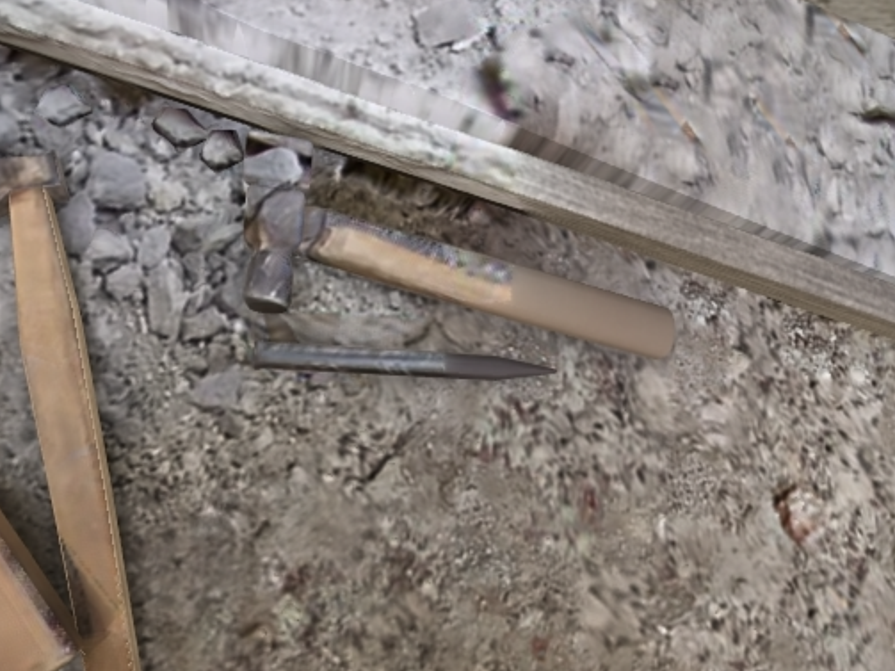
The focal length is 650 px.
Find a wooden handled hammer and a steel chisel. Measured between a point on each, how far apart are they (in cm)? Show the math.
Wooden handled hammer: at (296, 223), depth ~ 36.6 cm
Steel chisel: at (378, 356), depth ~ 38.8 cm
Gap across the image ~ 8.8 cm
Depth gap = 38.8 - 36.6 = 2.2 cm
Total distance = sqrt(gap across the image**2 + depth gap**2) = sqrt(8.8**2 + 2.2**2) = 9.1 cm
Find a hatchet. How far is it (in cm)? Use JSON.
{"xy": [68, 424], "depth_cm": 33.6}
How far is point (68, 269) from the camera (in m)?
0.368
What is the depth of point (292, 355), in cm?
37.6
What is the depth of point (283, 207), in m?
0.367
